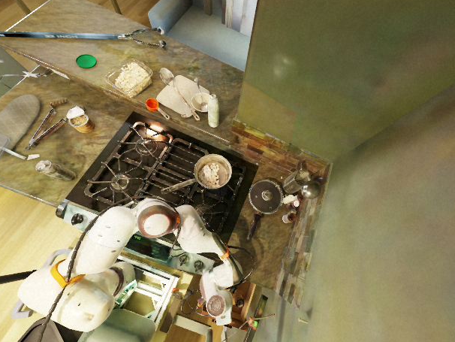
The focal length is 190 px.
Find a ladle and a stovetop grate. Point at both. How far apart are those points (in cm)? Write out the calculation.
Ladle: at (314, 187), depth ~ 84.8 cm
Stovetop grate: at (89, 194), depth ~ 89.8 cm
Gap in the image plane ~ 104.9 cm
Depth gap = 89.8 - 84.8 = 5.0 cm
Total distance = sqrt(gap in the image plane**2 + depth gap**2) = sqrt(104.9**2 + 5.0**2) = 105.0 cm
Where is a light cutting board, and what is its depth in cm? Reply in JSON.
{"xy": [170, 95], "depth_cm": 97.6}
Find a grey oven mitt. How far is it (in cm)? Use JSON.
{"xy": [29, 109], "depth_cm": 96.0}
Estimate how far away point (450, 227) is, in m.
0.343
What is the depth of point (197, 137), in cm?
113.3
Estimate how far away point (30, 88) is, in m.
1.021
